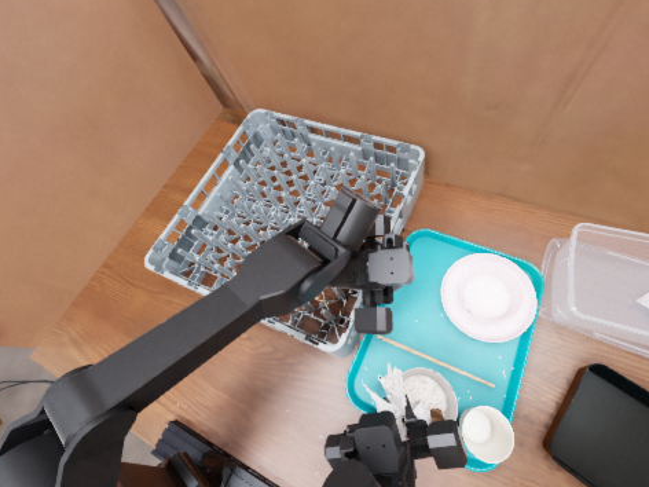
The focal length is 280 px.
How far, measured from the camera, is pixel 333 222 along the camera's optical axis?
0.328 m

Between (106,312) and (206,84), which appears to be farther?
(206,84)

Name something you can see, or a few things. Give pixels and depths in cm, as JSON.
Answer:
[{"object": "grey dishwasher rack", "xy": [260, 123], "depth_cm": 84.9}, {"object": "pale pink bowl", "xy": [488, 286], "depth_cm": 55.1}, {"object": "black bin", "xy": [622, 450], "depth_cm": 39.0}, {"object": "white cup", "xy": [480, 429], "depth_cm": 45.6}]

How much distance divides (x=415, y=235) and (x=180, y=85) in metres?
0.775

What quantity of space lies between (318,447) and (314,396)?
0.287ft

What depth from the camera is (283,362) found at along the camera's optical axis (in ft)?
2.007

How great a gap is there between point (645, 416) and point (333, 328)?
0.583m

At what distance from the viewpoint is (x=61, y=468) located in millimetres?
204

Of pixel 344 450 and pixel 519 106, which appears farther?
pixel 519 106

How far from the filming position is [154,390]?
0.235 meters

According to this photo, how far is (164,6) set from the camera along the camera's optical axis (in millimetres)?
770

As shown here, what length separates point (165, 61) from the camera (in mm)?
831

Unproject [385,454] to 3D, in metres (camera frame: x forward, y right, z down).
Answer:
(0.312, 0.076, 0.249)

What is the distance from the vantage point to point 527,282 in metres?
0.524

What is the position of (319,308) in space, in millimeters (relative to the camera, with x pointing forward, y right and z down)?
(641, 1, 151)

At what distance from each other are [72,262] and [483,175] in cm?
101.2

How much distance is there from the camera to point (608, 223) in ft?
1.776

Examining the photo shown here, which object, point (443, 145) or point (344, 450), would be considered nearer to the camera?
point (344, 450)
